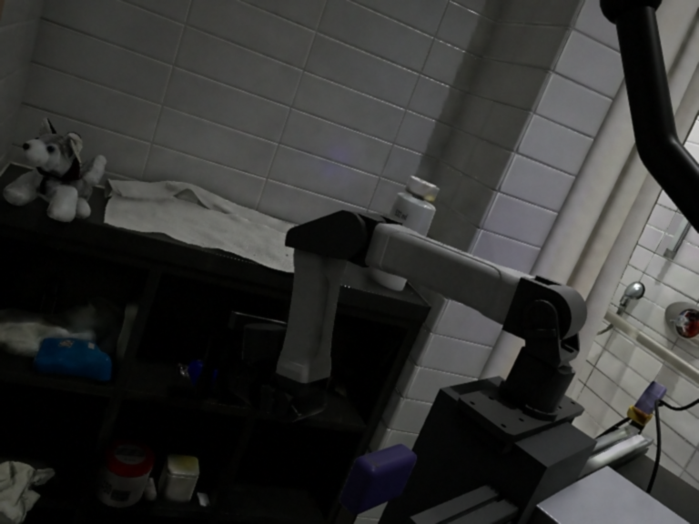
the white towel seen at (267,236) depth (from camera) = 1.2 meters
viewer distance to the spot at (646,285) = 2.1 meters
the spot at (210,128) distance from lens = 1.2 meters
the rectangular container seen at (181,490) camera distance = 1.3 meters
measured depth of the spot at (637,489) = 0.8 meters
